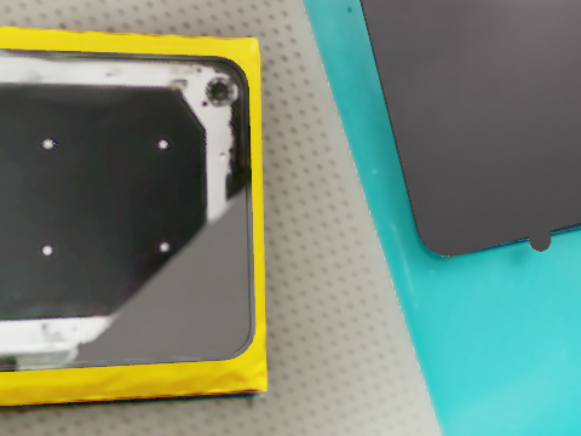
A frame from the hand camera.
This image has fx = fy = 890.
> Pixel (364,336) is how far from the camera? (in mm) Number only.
247
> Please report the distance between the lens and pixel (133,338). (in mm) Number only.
219
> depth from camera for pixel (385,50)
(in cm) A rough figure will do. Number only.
25
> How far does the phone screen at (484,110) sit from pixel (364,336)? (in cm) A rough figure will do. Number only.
7
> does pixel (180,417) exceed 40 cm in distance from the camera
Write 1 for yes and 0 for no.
0
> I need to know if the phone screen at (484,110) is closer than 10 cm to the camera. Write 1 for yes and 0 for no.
0
